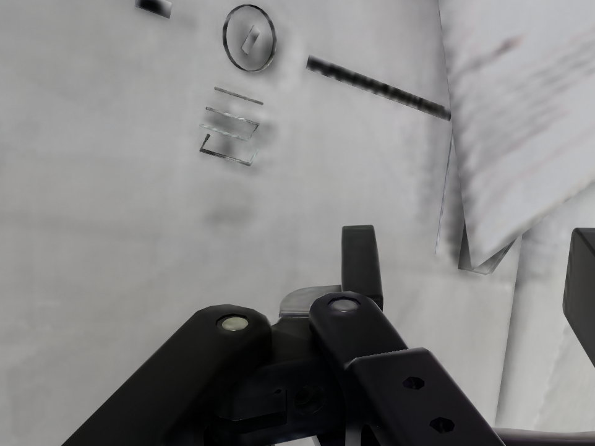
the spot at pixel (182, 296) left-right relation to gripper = Left
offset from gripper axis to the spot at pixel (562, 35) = Right: 0.046 m; up: 0.039 m
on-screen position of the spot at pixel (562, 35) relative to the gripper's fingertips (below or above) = Above
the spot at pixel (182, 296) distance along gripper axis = 0.022 m
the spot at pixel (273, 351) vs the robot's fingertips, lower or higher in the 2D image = Lower
